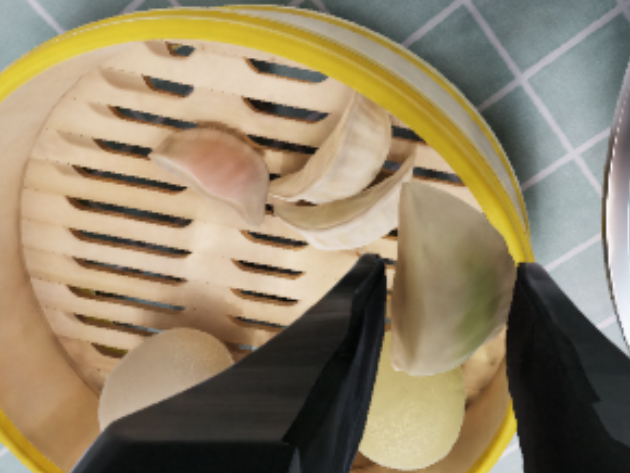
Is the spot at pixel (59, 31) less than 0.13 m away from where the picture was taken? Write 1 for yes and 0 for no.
0
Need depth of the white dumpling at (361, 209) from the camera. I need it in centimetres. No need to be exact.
The camera is 19 cm from the white dumpling at (361, 209).
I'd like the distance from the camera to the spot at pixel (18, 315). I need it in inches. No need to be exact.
That's 11 in.
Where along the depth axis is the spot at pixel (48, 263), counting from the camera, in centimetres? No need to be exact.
Looks like 27 cm.
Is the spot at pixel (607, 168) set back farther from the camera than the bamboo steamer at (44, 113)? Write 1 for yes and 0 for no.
0
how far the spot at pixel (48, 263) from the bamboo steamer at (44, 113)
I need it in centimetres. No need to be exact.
7 cm
